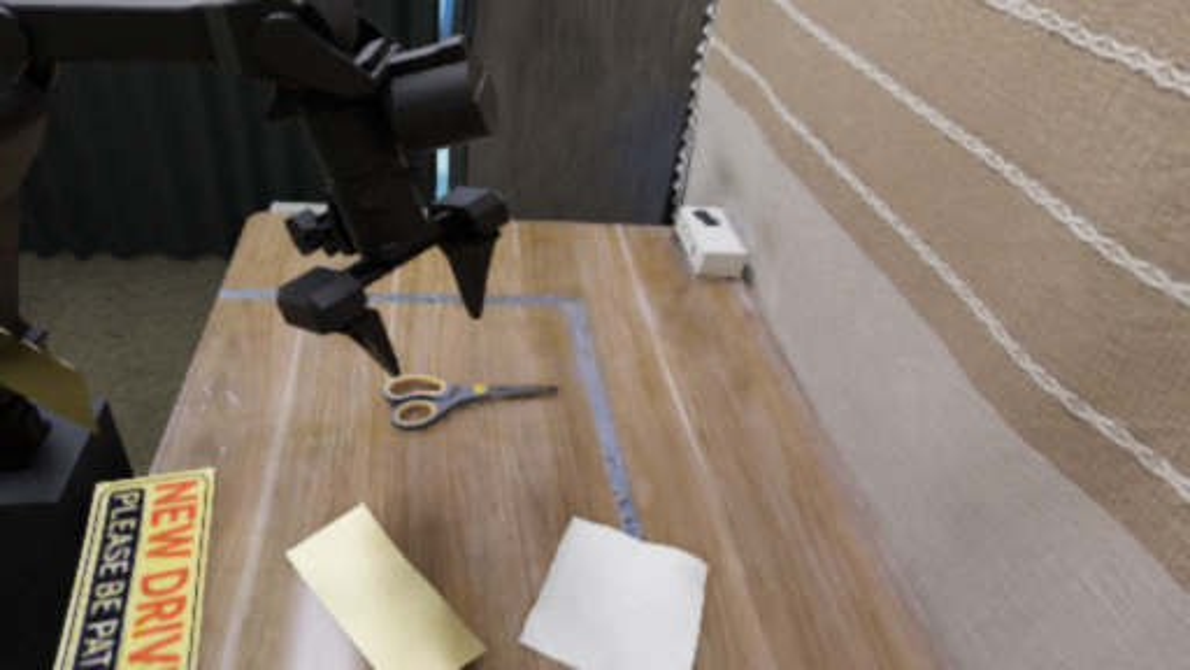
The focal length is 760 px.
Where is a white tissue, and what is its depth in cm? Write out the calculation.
Position in the image: (598, 573)
Edges: (546, 582), (699, 631)
Apparent size = √((699 - 546)² + (631 - 582)²) = 161 px
Physical size ≈ 14.4 cm
Distance = focal length · physical size / apparent size = 760 · 14.4 / 161 = 68.0 cm
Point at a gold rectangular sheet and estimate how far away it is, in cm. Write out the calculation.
Position in the image: (407, 608)
Edges: (348, 633), (418, 574)
Apparent size = √((418 - 348)² + (633 - 574)²) = 92 px
Physical size ≈ 7.6 cm
Distance = focal length · physical size / apparent size = 760 · 7.6 / 92 = 62.8 cm
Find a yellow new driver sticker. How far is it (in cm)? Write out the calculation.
Position in the image: (131, 615)
Edges: (79, 563), (204, 575)
Apparent size = √((204 - 79)² + (575 - 563)²) = 126 px
Physical size ≈ 10.7 cm
Distance = focal length · physical size / apparent size = 760 · 10.7 / 126 = 64.5 cm
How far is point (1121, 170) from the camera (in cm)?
50.7
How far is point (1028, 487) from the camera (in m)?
0.601
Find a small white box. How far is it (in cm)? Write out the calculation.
Position in the image: (712, 226)
Edges: (686, 254), (734, 230)
Apparent size = √((734 - 686)² + (254 - 230)²) = 54 px
Physical size ≈ 8.5 cm
Distance = focal length · physical size / apparent size = 760 · 8.5 / 54 = 119.6 cm
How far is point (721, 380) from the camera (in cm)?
96.7
